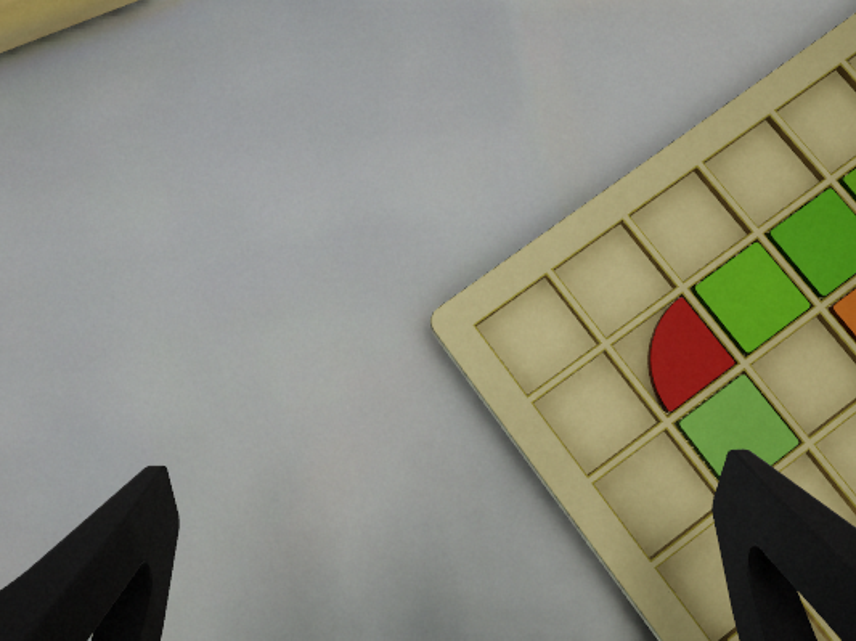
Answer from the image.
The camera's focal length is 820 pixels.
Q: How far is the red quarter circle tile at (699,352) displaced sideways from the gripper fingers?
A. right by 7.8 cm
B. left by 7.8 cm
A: A. right by 7.8 cm
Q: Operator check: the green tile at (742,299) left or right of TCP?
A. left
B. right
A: B. right
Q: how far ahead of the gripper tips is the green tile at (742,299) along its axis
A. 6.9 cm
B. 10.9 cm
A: B. 10.9 cm
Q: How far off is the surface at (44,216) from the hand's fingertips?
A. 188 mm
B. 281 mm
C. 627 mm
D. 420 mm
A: A. 188 mm
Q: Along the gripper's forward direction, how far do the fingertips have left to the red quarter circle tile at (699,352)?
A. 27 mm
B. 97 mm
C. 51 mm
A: B. 97 mm
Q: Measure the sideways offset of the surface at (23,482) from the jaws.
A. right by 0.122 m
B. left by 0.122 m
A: B. left by 0.122 m
